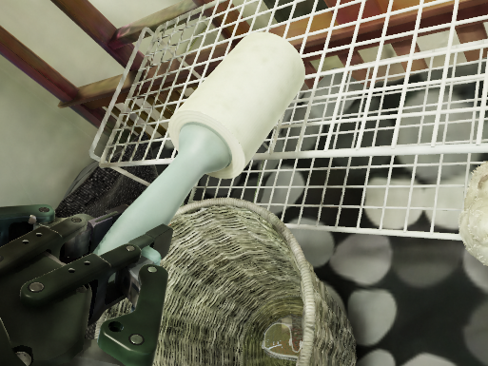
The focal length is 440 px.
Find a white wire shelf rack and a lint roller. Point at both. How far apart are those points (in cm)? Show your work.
White wire shelf rack: pixel (313, 227), depth ≈ 56.4 cm
Lint roller: pixel (267, 85), depth ≈ 30.9 cm
Gap in the image plane ≈ 16.4 cm
Depth gap = 56.4 - 30.9 = 25.5 cm
Total distance = √(gap in the image plane² + depth gap²) = √(16.4² + 25.5²) = 30.3 cm
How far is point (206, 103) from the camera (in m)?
0.290
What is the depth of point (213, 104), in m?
0.289
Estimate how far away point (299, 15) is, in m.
1.824
